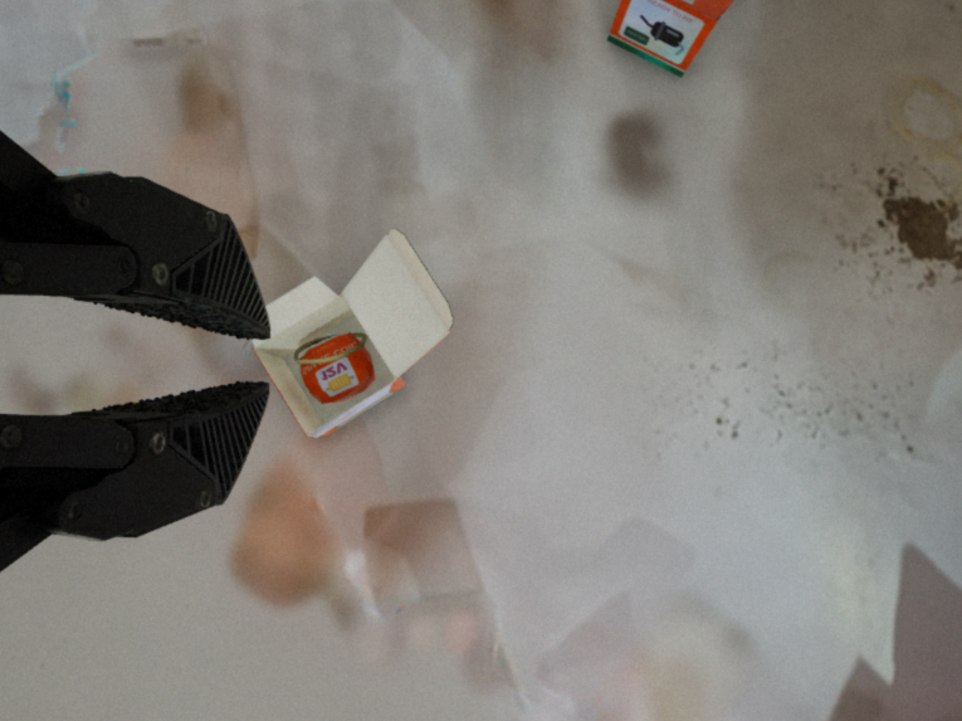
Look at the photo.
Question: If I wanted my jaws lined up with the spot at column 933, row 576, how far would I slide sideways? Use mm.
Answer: 309mm right

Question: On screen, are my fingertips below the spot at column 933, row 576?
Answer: No

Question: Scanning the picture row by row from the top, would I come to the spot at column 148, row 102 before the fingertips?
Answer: Yes

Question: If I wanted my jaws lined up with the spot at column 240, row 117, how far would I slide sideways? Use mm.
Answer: 66mm left

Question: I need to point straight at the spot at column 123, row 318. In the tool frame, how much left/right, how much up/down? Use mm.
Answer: 123mm left, 24mm up

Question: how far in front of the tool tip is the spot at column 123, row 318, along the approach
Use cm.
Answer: About 10.6cm

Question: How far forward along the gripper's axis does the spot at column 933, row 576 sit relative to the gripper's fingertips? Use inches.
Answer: About 5.5in

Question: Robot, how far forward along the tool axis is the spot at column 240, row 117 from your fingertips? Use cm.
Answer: About 12.2cm

